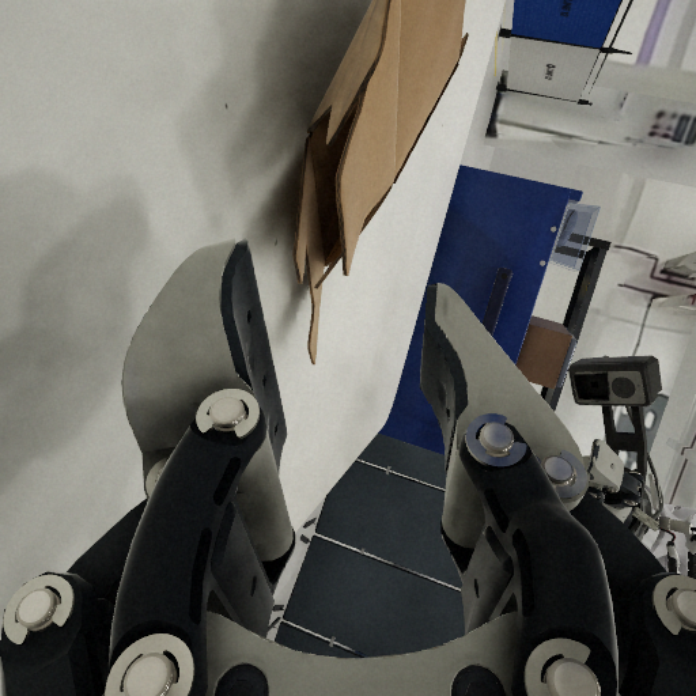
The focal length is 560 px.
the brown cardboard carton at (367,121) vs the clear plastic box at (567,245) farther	The clear plastic box
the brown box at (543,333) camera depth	803 millimetres
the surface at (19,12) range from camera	89 millimetres
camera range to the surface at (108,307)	131 millimetres
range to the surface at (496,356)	103 millimetres
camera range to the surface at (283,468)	320 millimetres
